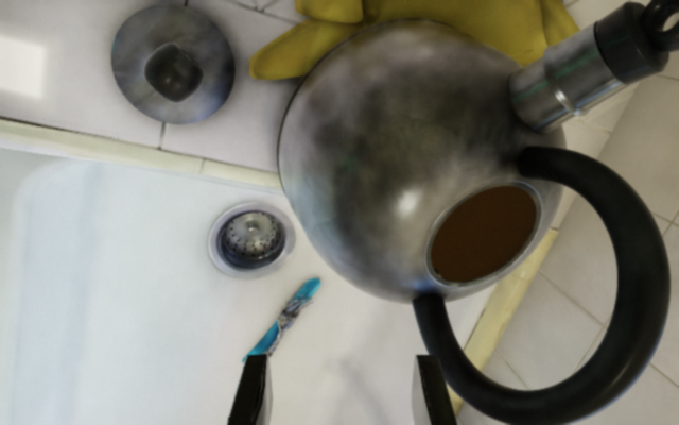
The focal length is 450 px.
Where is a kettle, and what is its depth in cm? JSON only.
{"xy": [410, 130], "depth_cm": 23.6}
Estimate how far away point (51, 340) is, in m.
0.486
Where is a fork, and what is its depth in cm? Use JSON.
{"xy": [283, 324], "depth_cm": 63.9}
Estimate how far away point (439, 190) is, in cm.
23.8
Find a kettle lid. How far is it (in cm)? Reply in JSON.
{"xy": [150, 67], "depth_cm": 25.6}
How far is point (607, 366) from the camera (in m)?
0.186
